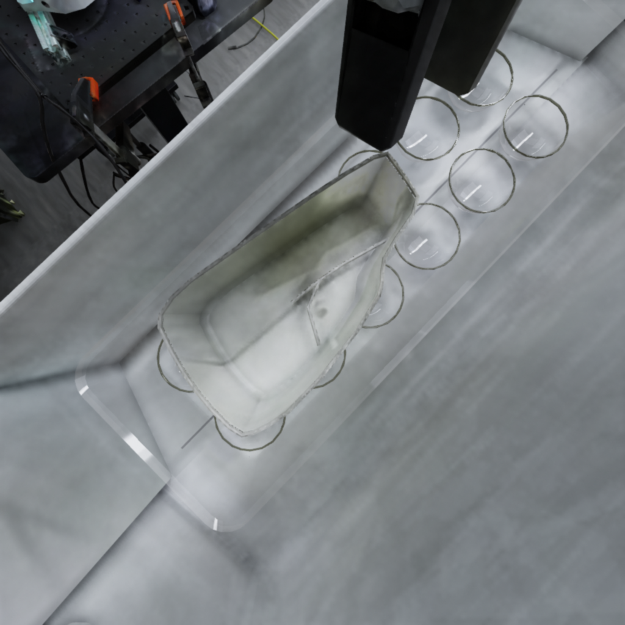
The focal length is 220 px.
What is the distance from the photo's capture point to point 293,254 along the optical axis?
13.7 centimetres

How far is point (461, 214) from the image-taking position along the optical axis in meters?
0.160

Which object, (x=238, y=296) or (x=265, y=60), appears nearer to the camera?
(x=265, y=60)

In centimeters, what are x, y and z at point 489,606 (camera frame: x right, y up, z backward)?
(5.2, -8.6, -6.5)

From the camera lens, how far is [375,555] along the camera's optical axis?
0.101 m

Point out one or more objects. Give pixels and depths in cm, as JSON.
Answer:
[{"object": "translucent dish", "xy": [282, 345], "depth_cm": 13.4}]

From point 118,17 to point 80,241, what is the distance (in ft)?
2.252

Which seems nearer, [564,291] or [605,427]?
[605,427]

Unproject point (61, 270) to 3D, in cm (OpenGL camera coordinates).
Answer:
(-8.7, 1.5, -7.8)

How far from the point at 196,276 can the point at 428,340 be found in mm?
149

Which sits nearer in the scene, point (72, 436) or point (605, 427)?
point (605, 427)

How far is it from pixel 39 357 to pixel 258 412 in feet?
0.328

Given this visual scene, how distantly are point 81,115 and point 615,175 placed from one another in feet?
2.242

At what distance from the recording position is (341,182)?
0.384 ft

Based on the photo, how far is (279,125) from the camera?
0.342ft

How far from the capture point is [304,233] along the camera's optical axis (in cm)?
13.5

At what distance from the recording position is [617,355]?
0.289 feet

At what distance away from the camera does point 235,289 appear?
135mm
